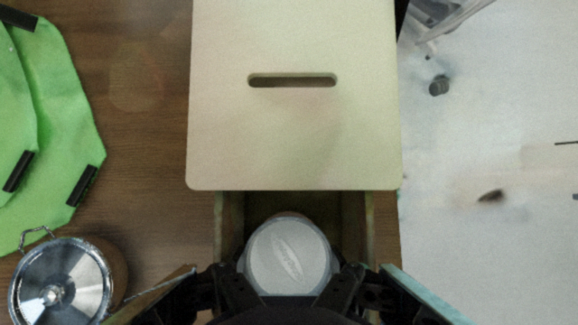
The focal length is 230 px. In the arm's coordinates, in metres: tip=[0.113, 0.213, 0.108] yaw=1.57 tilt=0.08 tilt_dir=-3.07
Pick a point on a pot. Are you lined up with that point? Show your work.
Pot: at (120, 279)
Spot straight below the gripper: (288, 245)
Error right in the picture ≈ -0.173 m
Error up in the picture ≈ -0.039 m
Picture right, in the arm's axes = (cos(yaw), sin(yaw)) = (cos(1.57), sin(1.57)) = (0.001, 1.000)
Picture up, in the arm's axes = (-sin(yaw), cos(yaw)) = (-1.000, 0.001)
Move = error right * picture right + error up * picture up = -0.173 * (0.001, 1.000) + (-0.039) * (-1.000, 0.001) = (0.039, -0.173) m
Target = tip + move = (0.113, 0.213) + (0.039, -0.173) = (0.152, 0.040) m
Distance to move = sqrt(0.039^2 + (-0.173)^2) = 0.177 m
Lined up (within 0.02 m)? 0.177 >= 0.02, so no
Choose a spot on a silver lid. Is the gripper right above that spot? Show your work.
Silver lid: at (45, 283)
Spot straight below the gripper: (288, 245)
Error right in the picture ≈ -0.230 m
Error up in the picture ≈ -0.034 m
Picture right, in the arm's axes = (cos(yaw), sin(yaw)) = (cos(1.57), sin(1.57)) = (0.001, 1.000)
Picture up, in the arm's axes = (-sin(yaw), cos(yaw)) = (-1.000, 0.001)
Move = error right * picture right + error up * picture up = -0.230 * (0.001, 1.000) + (-0.034) * (-1.000, 0.001) = (0.034, -0.230) m
Target = tip + move = (0.113, 0.213) + (0.034, -0.230) = (0.147, -0.017) m
Distance to move = sqrt(0.034^2 + (-0.230)^2) = 0.232 m
Lined up (within 0.02 m)? 0.232 >= 0.02, so no
